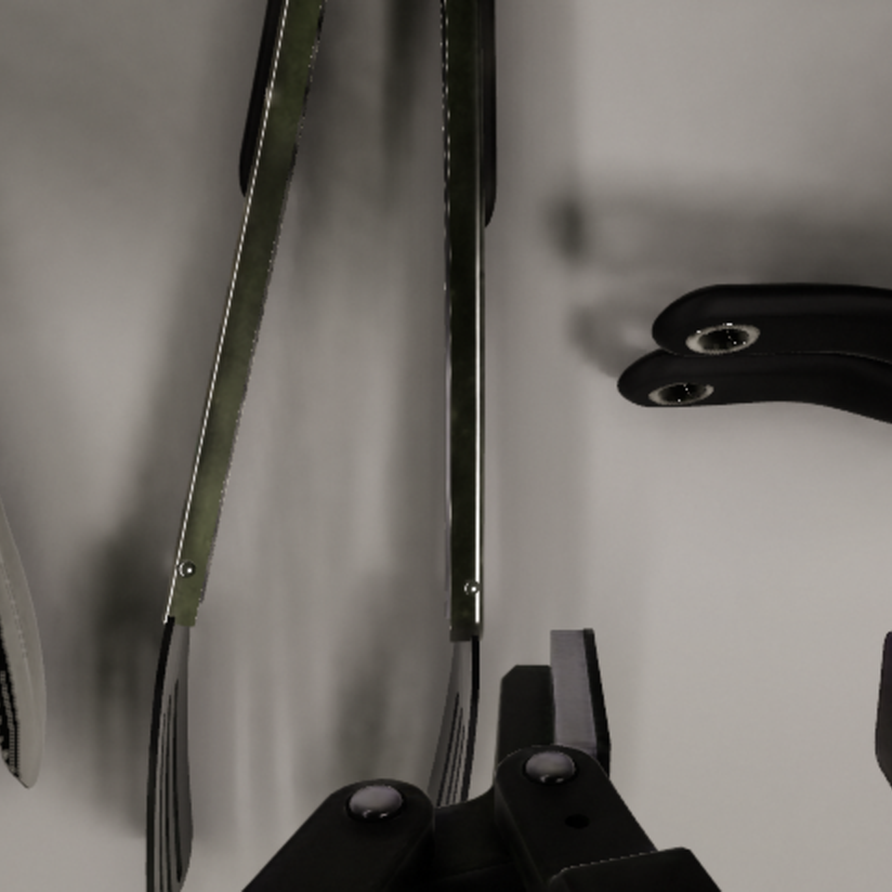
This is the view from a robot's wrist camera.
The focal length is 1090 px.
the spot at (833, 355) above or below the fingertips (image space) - Above.
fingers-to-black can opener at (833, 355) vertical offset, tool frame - Up by 1.4 inches.
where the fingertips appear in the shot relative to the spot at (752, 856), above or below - Above.
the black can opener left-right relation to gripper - Right.
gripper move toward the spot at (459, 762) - Left by 1.9 inches; down by 2.4 inches; forward by 3.5 inches.
